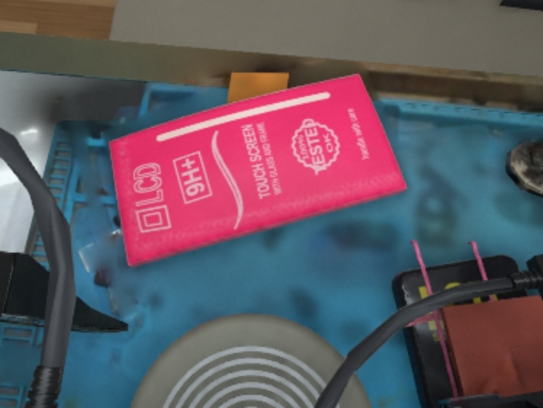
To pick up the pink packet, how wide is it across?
Probably around 84 mm.
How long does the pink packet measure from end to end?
177 mm, roughly.
